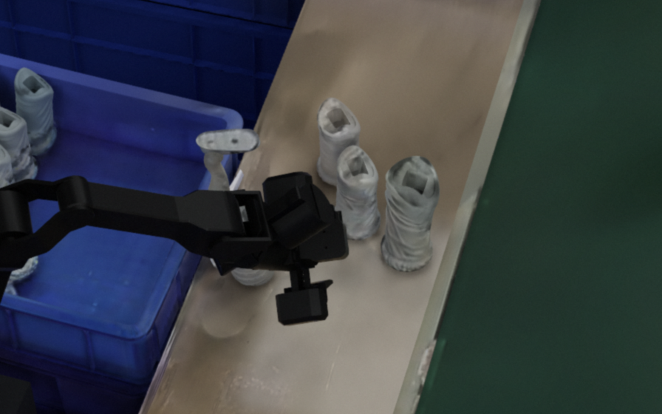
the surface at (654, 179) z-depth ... 2.78 m.
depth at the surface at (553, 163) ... 2.79 m.
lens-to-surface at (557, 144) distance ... 2.81 m.
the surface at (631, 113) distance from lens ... 2.85 m.
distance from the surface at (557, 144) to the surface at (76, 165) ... 0.69 m.
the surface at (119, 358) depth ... 2.60 m.
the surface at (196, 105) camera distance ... 2.77 m.
